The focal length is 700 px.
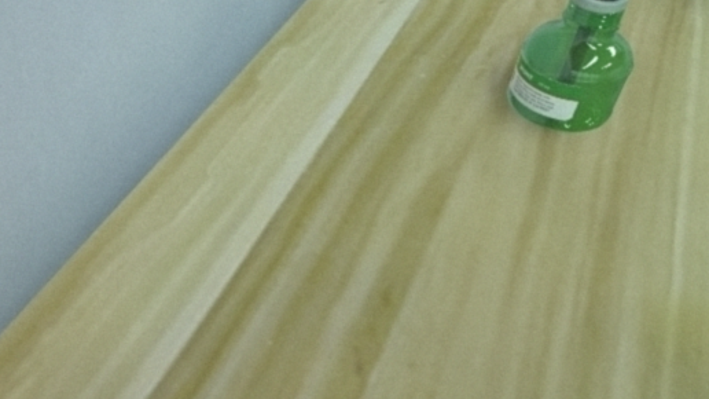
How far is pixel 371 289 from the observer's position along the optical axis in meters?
0.258

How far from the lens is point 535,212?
301 millimetres

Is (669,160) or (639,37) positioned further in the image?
(639,37)

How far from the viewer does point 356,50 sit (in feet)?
1.251

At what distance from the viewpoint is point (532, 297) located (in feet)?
0.871

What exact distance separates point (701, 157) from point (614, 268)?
3.58 inches

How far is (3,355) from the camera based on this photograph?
213 millimetres

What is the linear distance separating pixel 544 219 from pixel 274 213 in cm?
10.8

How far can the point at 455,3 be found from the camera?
431 mm

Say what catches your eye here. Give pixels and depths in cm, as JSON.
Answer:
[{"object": "green liquid bottle", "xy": [591, 59], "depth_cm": 32.4}]

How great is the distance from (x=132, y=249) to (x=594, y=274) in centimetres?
17.2

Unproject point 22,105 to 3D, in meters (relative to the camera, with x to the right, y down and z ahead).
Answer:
(-0.117, -0.034, 0.233)

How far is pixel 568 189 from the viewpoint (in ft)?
1.032

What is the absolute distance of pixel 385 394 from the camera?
226 mm

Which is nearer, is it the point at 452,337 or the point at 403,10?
the point at 452,337

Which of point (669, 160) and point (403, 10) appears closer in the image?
point (669, 160)

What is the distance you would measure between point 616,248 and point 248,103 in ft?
0.552

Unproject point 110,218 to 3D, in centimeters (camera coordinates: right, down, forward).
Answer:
(-9.7, 0.7, 26.7)
